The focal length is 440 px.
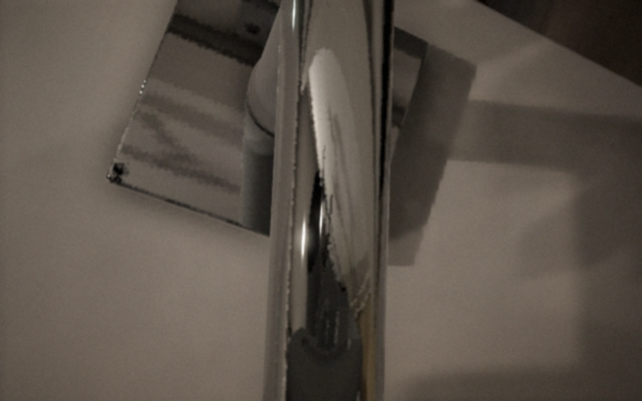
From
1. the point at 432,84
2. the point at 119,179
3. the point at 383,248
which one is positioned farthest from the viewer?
the point at 432,84

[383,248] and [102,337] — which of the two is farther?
[102,337]

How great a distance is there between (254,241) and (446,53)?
0.271ft

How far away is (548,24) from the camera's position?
1.70 metres

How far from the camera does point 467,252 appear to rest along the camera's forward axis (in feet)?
0.44

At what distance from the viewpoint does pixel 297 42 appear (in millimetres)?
63

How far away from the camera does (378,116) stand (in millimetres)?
62

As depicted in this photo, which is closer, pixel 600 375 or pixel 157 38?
pixel 157 38

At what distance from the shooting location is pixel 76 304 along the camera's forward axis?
108 mm

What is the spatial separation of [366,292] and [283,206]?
0.02m

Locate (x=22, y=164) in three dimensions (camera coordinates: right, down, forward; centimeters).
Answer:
(-7.2, -0.9, 10.7)

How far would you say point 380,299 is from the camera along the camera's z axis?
0.06m

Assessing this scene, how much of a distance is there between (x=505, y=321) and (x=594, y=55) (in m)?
1.57

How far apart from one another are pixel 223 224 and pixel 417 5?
89mm

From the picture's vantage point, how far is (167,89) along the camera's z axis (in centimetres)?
10.7

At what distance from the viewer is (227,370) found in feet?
0.38

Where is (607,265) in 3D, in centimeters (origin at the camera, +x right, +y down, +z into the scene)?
(9.5, 2.2, 14.8)

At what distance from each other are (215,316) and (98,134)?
0.06m

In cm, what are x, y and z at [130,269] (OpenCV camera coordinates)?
(-4.8, 1.7, 11.2)

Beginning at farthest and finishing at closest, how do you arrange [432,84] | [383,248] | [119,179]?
[432,84] → [119,179] → [383,248]

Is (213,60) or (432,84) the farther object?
(432,84)

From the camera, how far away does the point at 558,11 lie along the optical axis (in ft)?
5.47

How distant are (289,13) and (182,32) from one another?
54 millimetres
